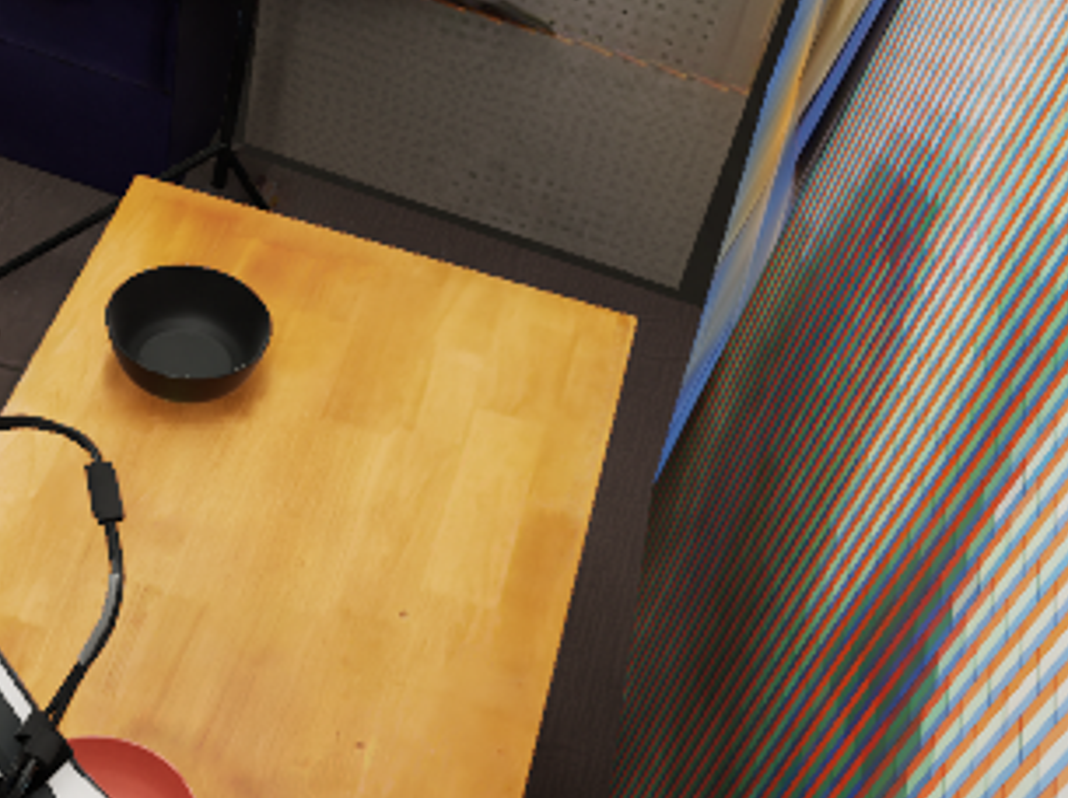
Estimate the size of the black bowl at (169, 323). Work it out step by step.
Actual size ≈ 16.7 cm
Edges: (109, 334), (272, 334)
Apparent size = 272 − 109 = 163 px
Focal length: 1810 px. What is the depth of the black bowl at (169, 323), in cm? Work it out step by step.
Distance from the camera = focal length × actual size ÷ apparent size = 1810 × 16.7 ÷ 163 = 185.4 cm
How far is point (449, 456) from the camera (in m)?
1.852
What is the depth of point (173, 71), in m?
2.928
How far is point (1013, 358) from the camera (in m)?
1.384
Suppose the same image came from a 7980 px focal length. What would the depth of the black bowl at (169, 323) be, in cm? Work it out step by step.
Distance from the camera = focal length × actual size ÷ apparent size = 7980 × 16.7 ÷ 163 = 817.6 cm
